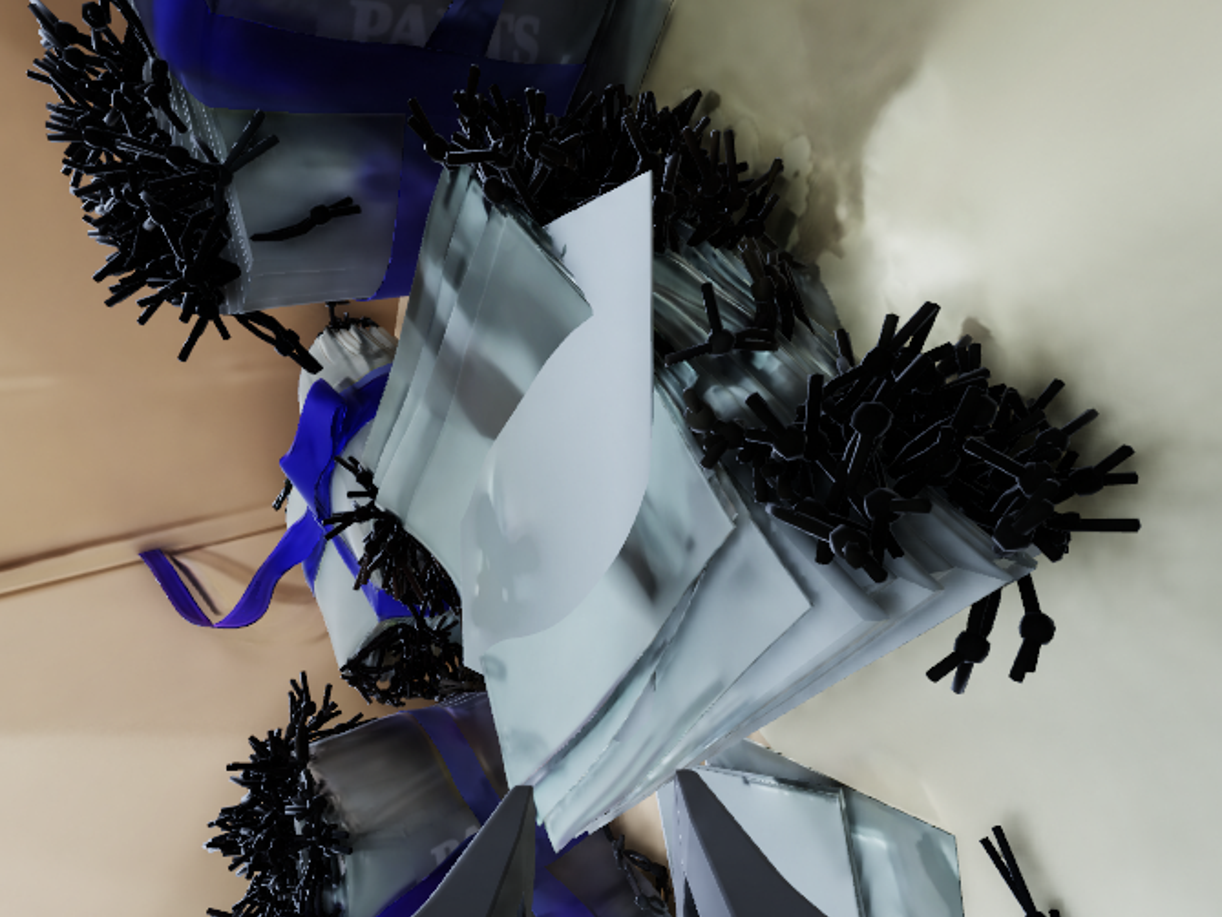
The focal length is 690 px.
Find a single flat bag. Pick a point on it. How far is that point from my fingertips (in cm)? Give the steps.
Where the fingertips would meet: at (603, 810), depth ≈ 10.8 cm
Single flat bag: at (589, 393), depth ≈ 23.8 cm
Forward = object depth - fingertip depth = 23.8 - 10.8 = 13.0 cm
Right of the fingertips ≈ -0.7 cm
Down from the fingertips ≈ -8.7 cm
Total distance = √(forward² + right² + down²) = √(13.0² + (-0.7)² + (-8.7)²) = 15.7 cm
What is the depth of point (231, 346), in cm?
53.2
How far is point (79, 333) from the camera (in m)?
0.468
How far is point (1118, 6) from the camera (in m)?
0.200
